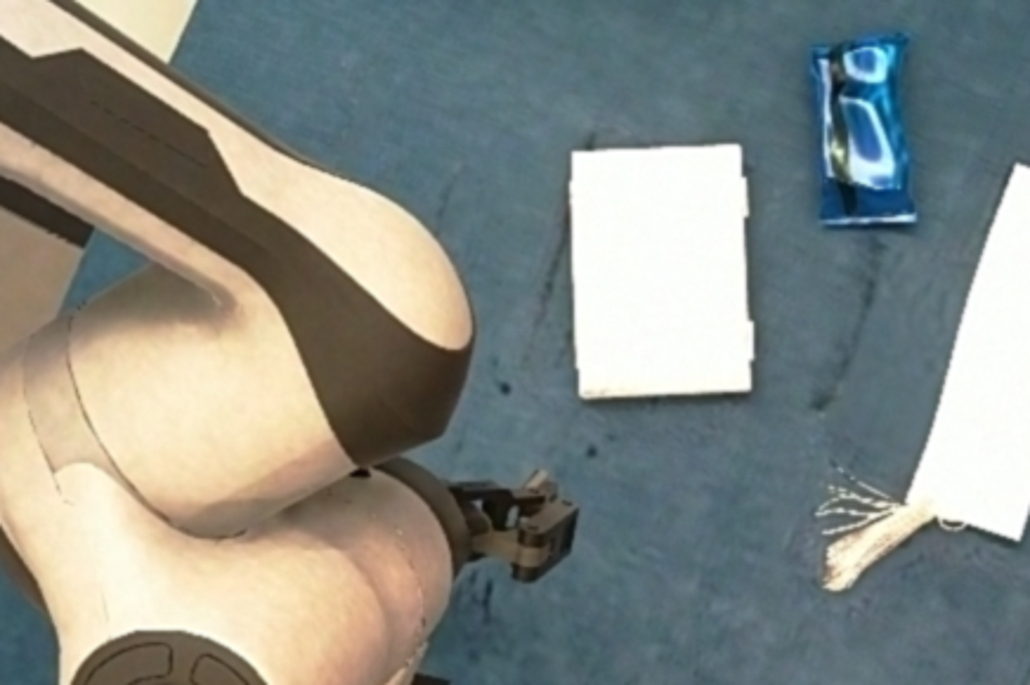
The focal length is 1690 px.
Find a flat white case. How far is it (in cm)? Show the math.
Location: (653, 312)
Endpoints: (656, 149), (666, 394)
Apparent span = sqrt((666 - 656)**2 + (394 - 149)**2) = 245 px
True span ~ 13.9 cm
Distance = focal length * true span / apparent span = 1690 * 13.9 / 245 = 95.9 cm
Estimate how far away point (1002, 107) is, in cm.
96.8
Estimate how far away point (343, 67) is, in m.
0.975
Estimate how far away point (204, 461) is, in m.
0.551
